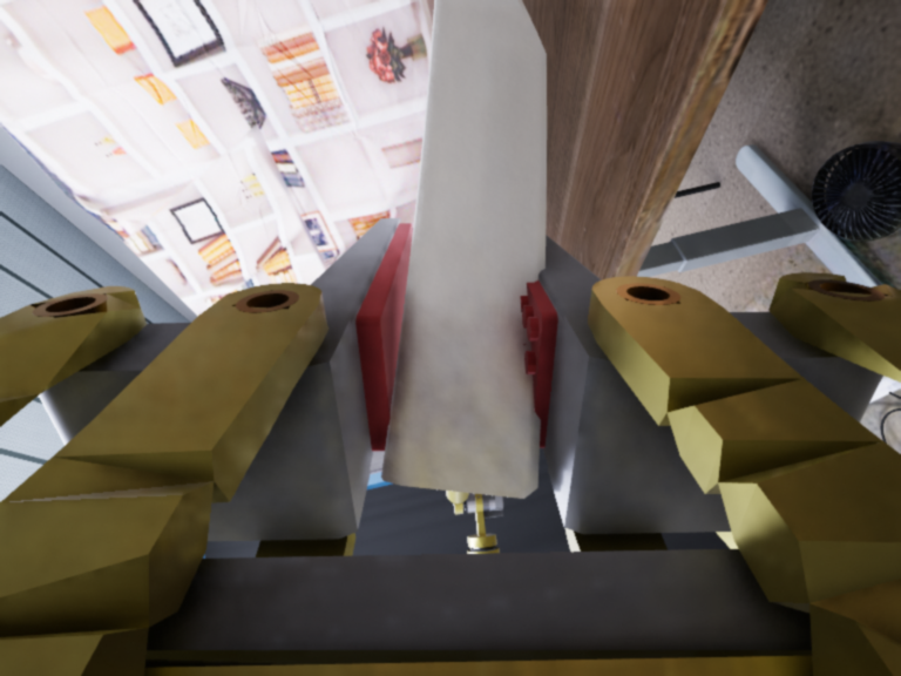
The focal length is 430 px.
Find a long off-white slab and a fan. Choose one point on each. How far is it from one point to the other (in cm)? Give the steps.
Long off-white slab: pixel (435, 418), depth ≈ 5.9 cm
Fan: pixel (847, 211), depth ≈ 95.3 cm
Gap in the image plane ≈ 92.4 cm
Depth gap = 95.3 − 5.9 = 89.4 cm
Straight-line distance = √(gap in the image plane² + depth gap²) = √(92.4² + 89.4²) = 128.6 cm
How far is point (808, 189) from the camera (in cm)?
112.5
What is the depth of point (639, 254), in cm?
36.7
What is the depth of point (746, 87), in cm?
123.8
